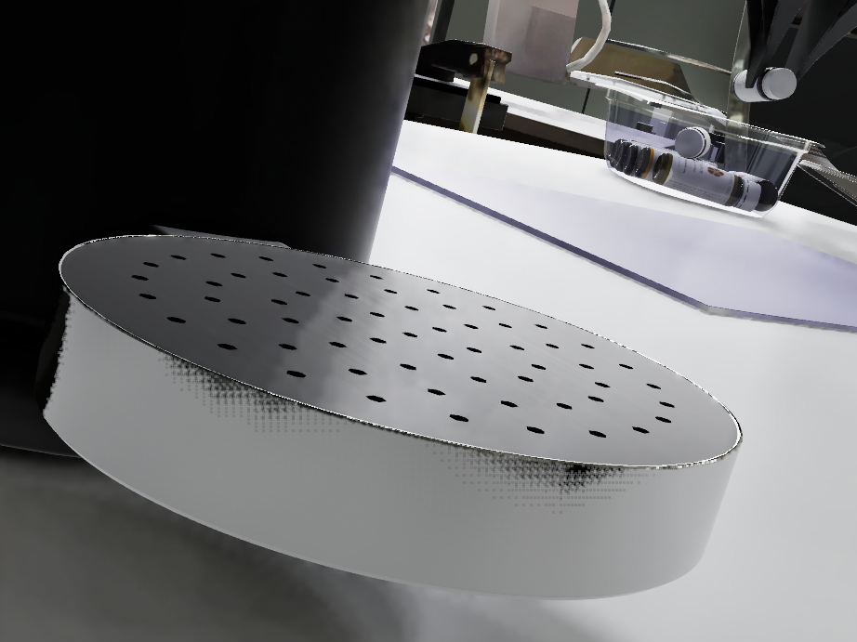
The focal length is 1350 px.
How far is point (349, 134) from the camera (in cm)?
22.3
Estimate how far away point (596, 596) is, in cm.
14.7
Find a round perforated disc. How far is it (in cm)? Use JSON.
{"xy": [208, 477], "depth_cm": 13.7}
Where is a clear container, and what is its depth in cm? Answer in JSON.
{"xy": [717, 146], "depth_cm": 97.2}
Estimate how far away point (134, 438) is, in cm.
14.1
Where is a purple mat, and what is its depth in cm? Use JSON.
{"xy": [706, 267], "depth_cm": 62.0}
